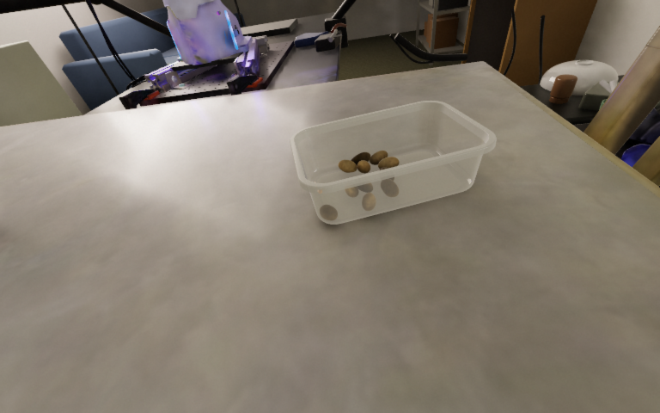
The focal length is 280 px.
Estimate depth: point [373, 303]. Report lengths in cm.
17.4 centimeters
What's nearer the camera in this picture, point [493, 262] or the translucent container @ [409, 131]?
Point [493, 262]
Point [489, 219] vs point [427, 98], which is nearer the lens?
Point [489, 219]
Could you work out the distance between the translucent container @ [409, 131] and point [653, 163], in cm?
26.3 centimeters
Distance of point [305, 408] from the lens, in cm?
13.8 centimeters
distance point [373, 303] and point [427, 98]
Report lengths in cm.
33.1 centimeters
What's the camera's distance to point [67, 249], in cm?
25.8 centimeters
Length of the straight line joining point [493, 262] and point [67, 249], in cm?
35.6 centimeters
